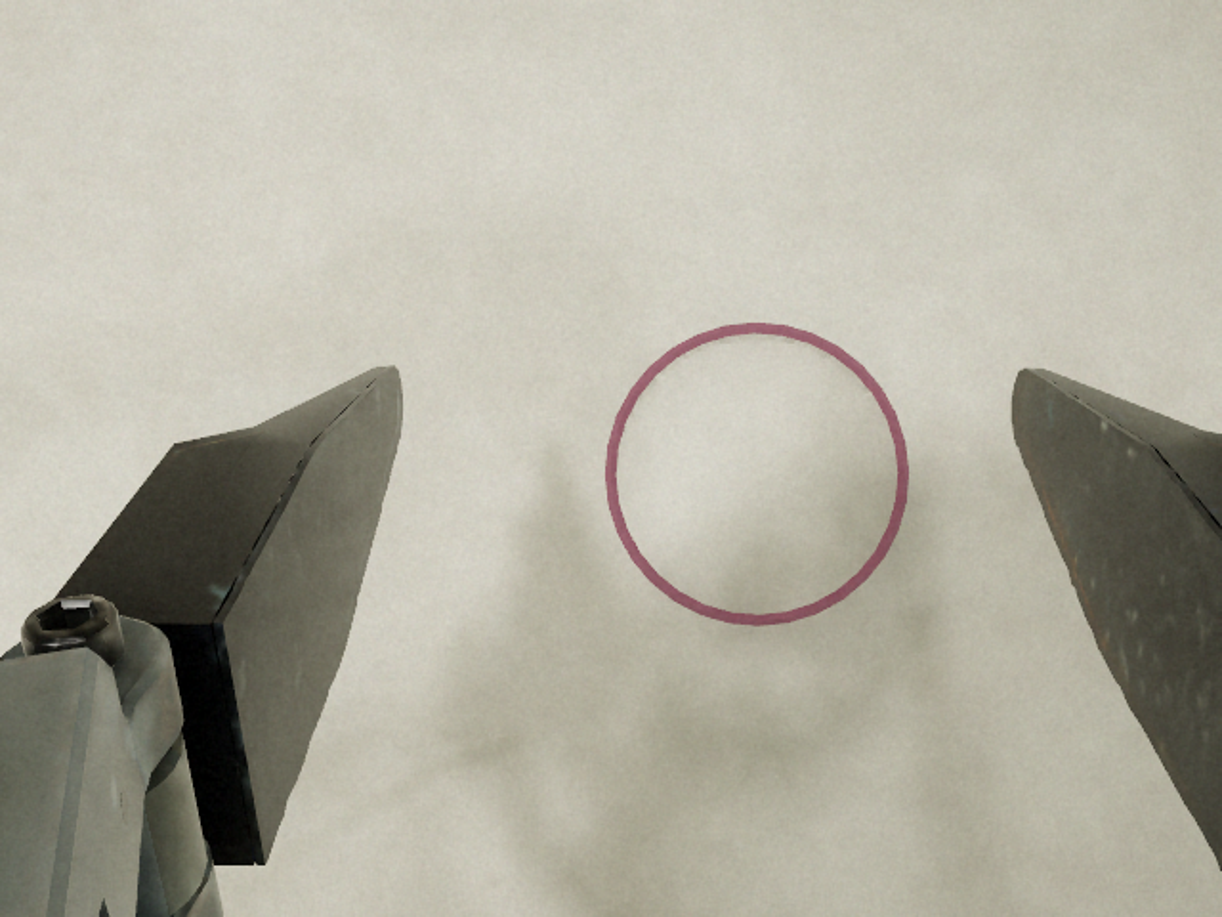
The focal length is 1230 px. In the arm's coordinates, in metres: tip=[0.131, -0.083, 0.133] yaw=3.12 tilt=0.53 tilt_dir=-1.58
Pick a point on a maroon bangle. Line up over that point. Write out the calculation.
Maroon bangle: pixel (823, 344)
Where the gripper would land: (686, 431)
Offset right in the picture: about 0.022 m
Offset up in the picture: about 0.013 m
Picture right, in the arm's axes = (cos(yaw), sin(yaw)) = (cos(3.12), sin(3.12)) = (-1.000, 0.022)
Picture up, in the arm's axes = (-sin(yaw), cos(yaw)) = (-0.022, -1.000)
Move = offset right * picture right + offset up * picture up = 0.022 * (-1.000, 0.022) + 0.013 * (-0.022, -1.000) = (-0.022, -0.013) m
Goal = tip + move = (0.131, -0.083) + (-0.022, -0.013) = (0.109, -0.096) m
Distance to move = sqrt((-0.022)^2 + (-0.013)^2) = 0.026 m
Lined up to begin with (within 0.02 m)? 0.026 >= 0.02, so no
